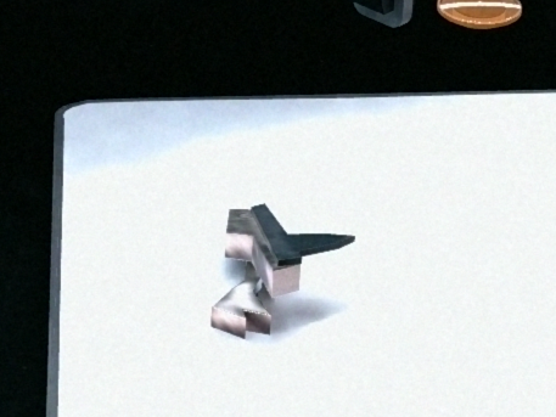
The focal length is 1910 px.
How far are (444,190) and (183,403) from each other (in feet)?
0.437

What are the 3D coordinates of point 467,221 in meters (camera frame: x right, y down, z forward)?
(0.058, 0.004, 0.580)

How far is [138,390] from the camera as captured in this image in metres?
0.506

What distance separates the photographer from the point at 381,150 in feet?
2.017

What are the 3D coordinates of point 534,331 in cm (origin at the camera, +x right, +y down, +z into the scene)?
(7.1, 3.4, 53.3)

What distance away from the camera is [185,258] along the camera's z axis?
55.9 cm

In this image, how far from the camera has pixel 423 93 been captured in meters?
0.647

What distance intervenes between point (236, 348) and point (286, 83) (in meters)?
0.158

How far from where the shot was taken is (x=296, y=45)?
0.682 m

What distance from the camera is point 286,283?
0.515 meters

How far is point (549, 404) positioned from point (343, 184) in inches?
4.74

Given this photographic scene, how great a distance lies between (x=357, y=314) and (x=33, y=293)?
93 mm

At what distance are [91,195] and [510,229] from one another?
128 mm

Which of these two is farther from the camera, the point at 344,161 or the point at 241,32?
the point at 241,32

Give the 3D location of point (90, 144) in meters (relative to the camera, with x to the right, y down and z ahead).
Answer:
(-0.060, -0.021, 0.614)

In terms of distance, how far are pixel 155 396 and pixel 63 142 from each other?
13.6 centimetres

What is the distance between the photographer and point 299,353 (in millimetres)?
522

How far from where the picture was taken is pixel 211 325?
53.0cm

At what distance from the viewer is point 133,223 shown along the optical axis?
0.575 m

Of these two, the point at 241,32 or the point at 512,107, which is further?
the point at 241,32
